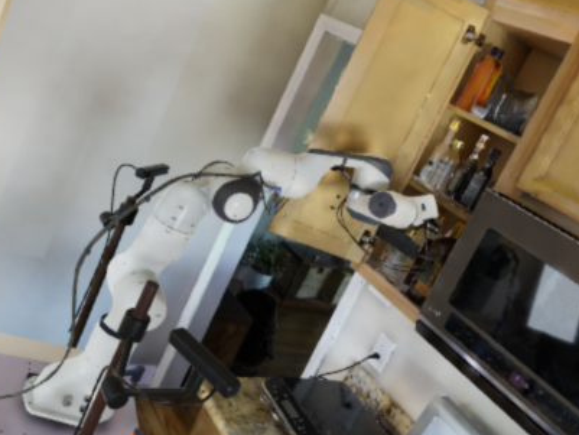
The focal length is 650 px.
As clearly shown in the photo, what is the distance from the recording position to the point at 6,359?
172.4 centimetres

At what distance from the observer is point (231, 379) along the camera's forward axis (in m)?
1.105

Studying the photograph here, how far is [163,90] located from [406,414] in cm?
161.7

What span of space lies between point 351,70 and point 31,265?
175.0 centimetres

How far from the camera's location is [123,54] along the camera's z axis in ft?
8.568

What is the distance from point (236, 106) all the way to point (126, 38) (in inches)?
23.93

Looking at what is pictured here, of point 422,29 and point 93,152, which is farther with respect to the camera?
point 93,152

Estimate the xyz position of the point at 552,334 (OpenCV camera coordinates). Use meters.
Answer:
(0.589, 0.261, 1.462)

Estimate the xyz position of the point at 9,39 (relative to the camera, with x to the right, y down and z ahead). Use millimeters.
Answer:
(-1023, -650, 2375)

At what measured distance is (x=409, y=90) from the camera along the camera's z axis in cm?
190.1

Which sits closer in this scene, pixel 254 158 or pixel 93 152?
pixel 254 158

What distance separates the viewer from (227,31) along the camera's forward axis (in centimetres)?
279.2

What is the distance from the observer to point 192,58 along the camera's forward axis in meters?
2.771

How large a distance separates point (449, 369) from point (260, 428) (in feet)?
2.106

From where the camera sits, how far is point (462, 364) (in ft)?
5.383

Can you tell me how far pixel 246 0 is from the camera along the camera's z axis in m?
2.769

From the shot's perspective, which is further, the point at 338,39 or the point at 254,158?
the point at 338,39
